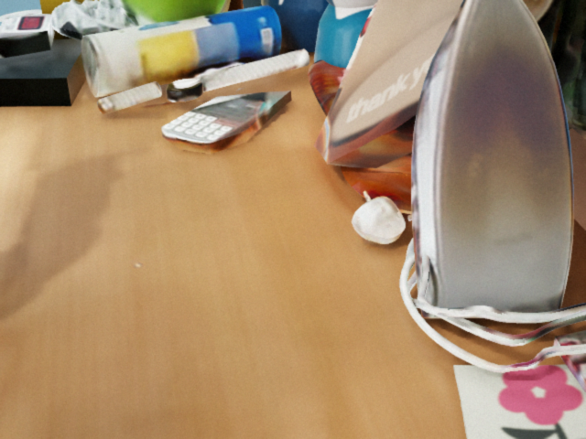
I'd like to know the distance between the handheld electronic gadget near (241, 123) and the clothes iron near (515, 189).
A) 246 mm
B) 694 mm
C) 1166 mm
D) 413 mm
D
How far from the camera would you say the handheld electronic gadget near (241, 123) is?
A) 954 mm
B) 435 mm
A
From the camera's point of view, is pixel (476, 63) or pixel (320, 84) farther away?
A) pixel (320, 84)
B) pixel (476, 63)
A
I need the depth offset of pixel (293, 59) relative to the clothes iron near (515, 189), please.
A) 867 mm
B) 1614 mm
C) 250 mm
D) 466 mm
D
